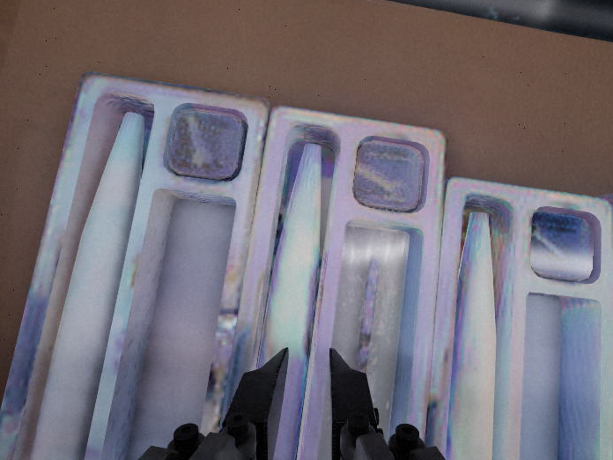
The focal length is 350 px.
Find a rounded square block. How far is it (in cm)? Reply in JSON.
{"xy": [550, 249], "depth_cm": 20.6}
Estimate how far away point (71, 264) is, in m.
0.19
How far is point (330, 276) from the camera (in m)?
0.19
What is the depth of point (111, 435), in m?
0.18
